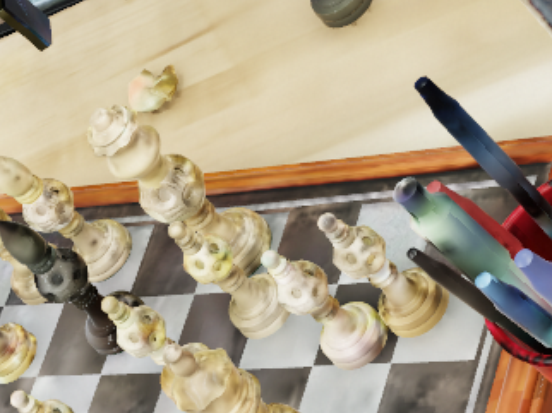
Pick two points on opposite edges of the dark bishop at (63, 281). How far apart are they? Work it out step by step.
Actual size ≈ 2.5 cm
Edge pixels: (49, 301), (82, 256)
Size in the image = √((82 - 49)² + (301 - 256)²) = 56 px
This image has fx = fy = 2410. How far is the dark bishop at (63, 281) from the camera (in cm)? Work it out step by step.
Distance from the camera = focal length · actual size / size in the image = 2410 · 2.5 / 56 = 107.6 cm
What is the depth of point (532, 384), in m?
0.923
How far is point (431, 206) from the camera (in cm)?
83.8
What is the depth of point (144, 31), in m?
1.246
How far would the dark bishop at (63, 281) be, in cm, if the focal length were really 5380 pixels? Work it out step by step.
Distance from the camera = focal length · actual size / size in the image = 5380 · 2.5 / 56 = 240.2 cm
